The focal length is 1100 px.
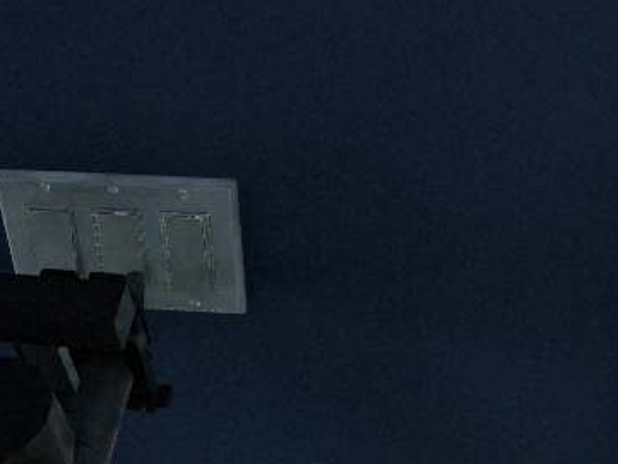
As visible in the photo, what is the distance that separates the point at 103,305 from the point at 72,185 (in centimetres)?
19.4

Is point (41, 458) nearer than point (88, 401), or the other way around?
point (41, 458)

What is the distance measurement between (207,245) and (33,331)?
0.653ft

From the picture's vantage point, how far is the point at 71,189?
0.720m

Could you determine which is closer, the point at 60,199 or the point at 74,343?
the point at 74,343

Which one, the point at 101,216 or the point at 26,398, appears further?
the point at 101,216

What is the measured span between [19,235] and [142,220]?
0.089m

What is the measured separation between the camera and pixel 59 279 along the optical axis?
1.822ft

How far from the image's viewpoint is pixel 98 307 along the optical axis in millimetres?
543

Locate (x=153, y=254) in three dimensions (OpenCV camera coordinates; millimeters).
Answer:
(-106, 15, 747)

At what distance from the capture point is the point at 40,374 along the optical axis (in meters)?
0.526

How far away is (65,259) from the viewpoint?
2.472 ft

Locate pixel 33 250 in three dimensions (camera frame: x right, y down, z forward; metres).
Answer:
(-0.189, 0.013, 0.755)

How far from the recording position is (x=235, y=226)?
2.383 ft

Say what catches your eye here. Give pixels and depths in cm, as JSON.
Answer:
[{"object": "wall light switch", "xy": [221, 208], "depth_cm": 71.6}, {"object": "switch paddle", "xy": [59, 240], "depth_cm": 74.5}]

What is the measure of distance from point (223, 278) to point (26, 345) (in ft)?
0.688

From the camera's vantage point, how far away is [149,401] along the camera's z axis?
0.654 metres

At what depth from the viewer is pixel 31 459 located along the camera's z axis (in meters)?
0.512
